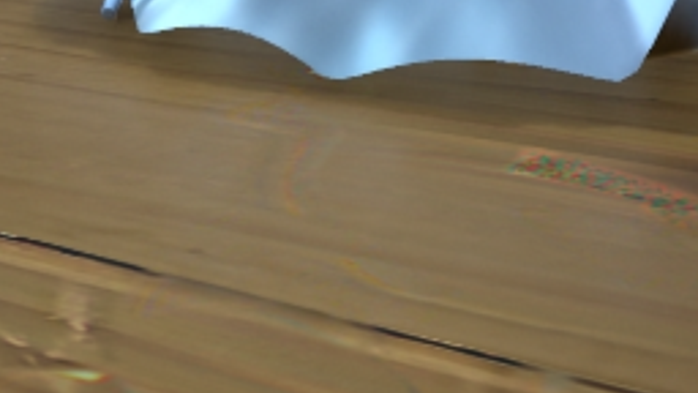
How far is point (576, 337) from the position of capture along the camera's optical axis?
0.912 feet

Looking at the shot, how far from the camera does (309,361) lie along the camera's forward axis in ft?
0.889

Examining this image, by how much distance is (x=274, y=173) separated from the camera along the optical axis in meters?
0.360

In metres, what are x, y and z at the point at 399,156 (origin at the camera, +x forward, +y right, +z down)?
(0.368, 0.011, -0.008)

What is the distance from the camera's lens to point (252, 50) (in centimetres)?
45.8

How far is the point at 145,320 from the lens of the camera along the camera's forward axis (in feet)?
0.944

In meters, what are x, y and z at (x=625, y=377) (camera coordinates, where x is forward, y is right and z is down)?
(0.263, 0.042, 0.027)

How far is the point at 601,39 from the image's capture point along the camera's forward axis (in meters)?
0.405

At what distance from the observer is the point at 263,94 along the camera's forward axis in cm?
41.7

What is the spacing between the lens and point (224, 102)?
41.1 cm

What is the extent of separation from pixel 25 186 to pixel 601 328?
0.133 meters

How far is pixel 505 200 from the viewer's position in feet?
1.117

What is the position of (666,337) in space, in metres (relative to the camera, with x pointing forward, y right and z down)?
(0.277, 0.051, 0.022)

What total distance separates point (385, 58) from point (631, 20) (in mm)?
58
